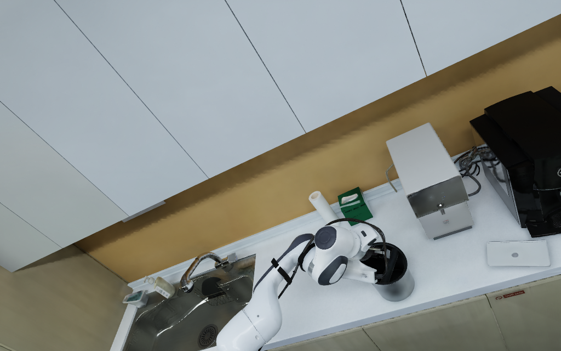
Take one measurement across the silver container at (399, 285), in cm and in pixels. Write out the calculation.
Real size ~ 13.9 cm
Edge pixels: (380, 295), (414, 279)
Size in pixels = sqrt((414 - 380)**2 + (295 - 279)**2) = 38 px
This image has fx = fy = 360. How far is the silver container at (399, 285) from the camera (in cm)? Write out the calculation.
Depth = focal length * real size / size in pixels = 360 * 13.9 / 38 = 131.7 cm
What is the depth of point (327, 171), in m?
1.713
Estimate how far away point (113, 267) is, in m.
2.220
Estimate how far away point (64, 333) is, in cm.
183.6
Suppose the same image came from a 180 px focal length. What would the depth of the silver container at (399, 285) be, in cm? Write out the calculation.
Depth = focal length * real size / size in pixels = 180 * 13.9 / 38 = 65.8 cm
